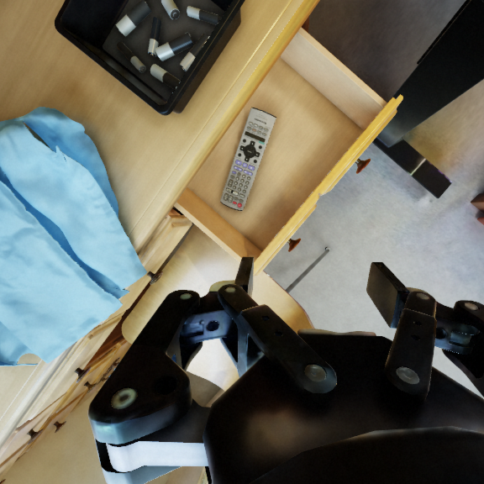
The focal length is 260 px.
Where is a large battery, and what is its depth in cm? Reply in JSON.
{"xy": [139, 16], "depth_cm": 33.9}
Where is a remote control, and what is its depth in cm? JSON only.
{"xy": [232, 192], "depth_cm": 52.9}
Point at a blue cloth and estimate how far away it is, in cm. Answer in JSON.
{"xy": [66, 242], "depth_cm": 39.1}
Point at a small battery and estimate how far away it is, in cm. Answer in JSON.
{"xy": [215, 18], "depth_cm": 33.2}
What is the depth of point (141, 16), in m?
0.34
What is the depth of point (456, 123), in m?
1.02
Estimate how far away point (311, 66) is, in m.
0.45
